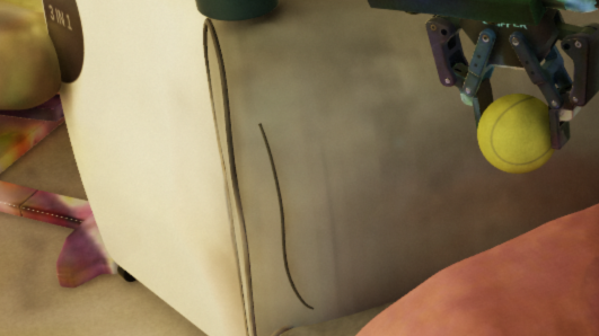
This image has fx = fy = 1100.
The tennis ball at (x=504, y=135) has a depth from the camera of 33.9 inches.
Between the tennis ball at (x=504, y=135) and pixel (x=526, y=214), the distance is 10.5 inches.
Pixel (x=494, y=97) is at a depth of 41.6 inches.
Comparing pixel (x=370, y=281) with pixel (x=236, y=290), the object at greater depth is pixel (x=236, y=290).
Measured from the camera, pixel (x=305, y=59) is 42.2 inches away.
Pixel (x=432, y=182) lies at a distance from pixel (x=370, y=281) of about 4.7 inches.
